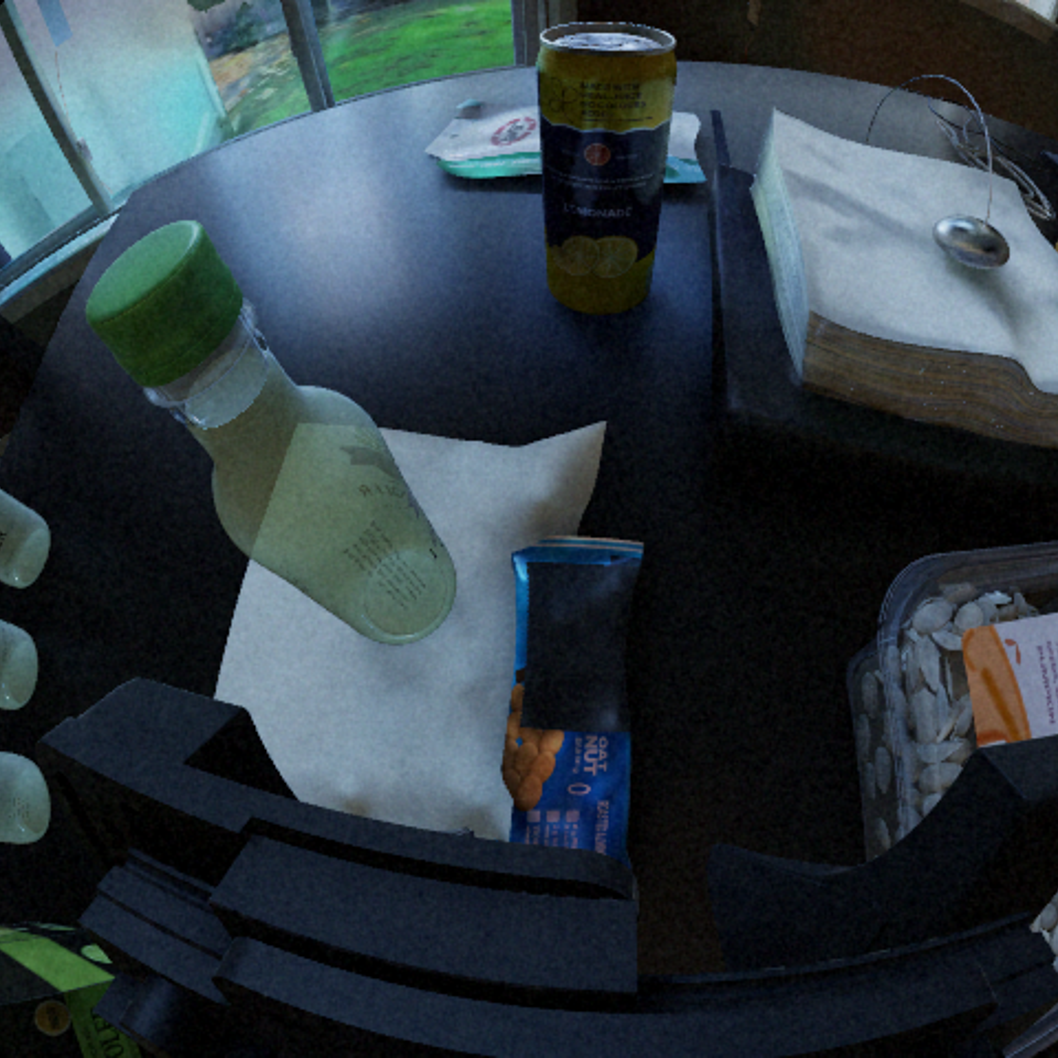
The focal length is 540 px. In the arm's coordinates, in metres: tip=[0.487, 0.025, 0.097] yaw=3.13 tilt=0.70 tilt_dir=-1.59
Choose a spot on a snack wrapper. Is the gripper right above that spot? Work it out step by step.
Snack wrapper: pixel (580, 781)
Where the gripper would land: (590, 837)
Gap right in the picture ≈ -0.005 m
Gap up in the picture ≈ 0.020 m
Picture right, in the arm's axes = (cos(yaw), sin(yaw)) = (cos(3.13), sin(3.13)) = (-1.000, 0.012)
Picture up, in the arm's axes = (-sin(yaw), cos(yaw)) = (-0.012, -1.000)
Move = gap right × picture right + gap up × picture up = -0.005 × (-1.000, 0.012) + 0.020 × (-0.012, -1.000) = (0.005, -0.020) m
Target = tip + move = (0.487, 0.025) + (0.005, -0.020) = (0.492, 0.005) m
Distance to move = √(0.005² + (-0.020)²) = 0.021 m
Lined up (within 0.02 m)? 0.021 ≥ 0.02, so no
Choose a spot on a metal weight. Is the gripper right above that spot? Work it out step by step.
Metal weight: pixel (948, 234)
Where the gripper would land: (590, 837)
Gap right in the picture ≈ 0.141 m
Gap up in the picture ≈ 0.231 m
Picture right, in the arm's axes = (cos(yaw), sin(yaw)) = (cos(3.13), sin(3.13)) = (-1.000, 0.012)
Picture up, in the arm's axes = (-sin(yaw), cos(yaw)) = (-0.012, -1.000)
Move = gap right × picture right + gap up × picture up = 0.141 × (-1.000, 0.012) + 0.231 × (-0.012, -1.000) = (-0.144, -0.229) m
Target = tip + move = (0.487, 0.025) + (-0.144, -0.229) = (0.343, -0.204) m
Distance to move = √((-0.144)² + (-0.229)²) = 0.271 m
Lined up (within 0.02 m)? 0.271 ≥ 0.02, so no
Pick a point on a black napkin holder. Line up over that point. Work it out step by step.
Black napkin holder: pixel (792, 433)
Where the gripper would land: (590, 837)
Gap right in the picture ≈ 0.068 m
Gap up in the picture ≈ 0.150 m
Picture right, in the arm's axes = (cos(yaw), sin(yaw)) = (cos(3.13), sin(3.13)) = (-1.000, 0.012)
Picture up, in the arm's axes = (-sin(yaw), cos(yaw)) = (-0.012, -1.000)
Move = gap right × picture right + gap up × picture up = 0.068 × (-1.000, 0.012) + 0.150 × (-0.012, -1.000) = (-0.070, -0.149) m
Target = tip + move = (0.487, 0.025) + (-0.070, -0.149) = (0.417, -0.124) m
Distance to move = √((-0.070)² + (-0.149)²) = 0.165 m
Lined up before moving (within 0.02 m)? 0.165 ≥ 0.02, so no
